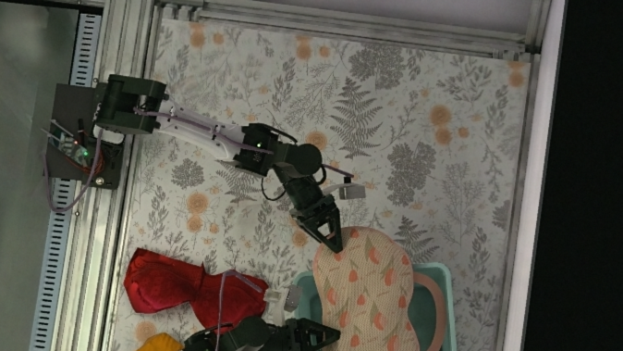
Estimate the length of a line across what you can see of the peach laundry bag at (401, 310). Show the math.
True span ≈ 23.3 cm
Endpoints: (322, 316), (445, 308)
Span in pixels = sqrt((445 - 322)^2 + (316 - 308)^2) = 123 px
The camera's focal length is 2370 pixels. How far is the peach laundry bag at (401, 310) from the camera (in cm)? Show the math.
Distance = focal length * true span / span in pixels = 2370 * 23.3 / 123 = 449.0 cm
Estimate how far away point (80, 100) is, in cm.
449.9
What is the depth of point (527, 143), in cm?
445.7
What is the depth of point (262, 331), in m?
4.074
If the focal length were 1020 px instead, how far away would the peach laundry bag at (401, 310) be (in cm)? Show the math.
Distance = focal length * true span / span in pixels = 1020 * 23.3 / 123 = 193.2 cm
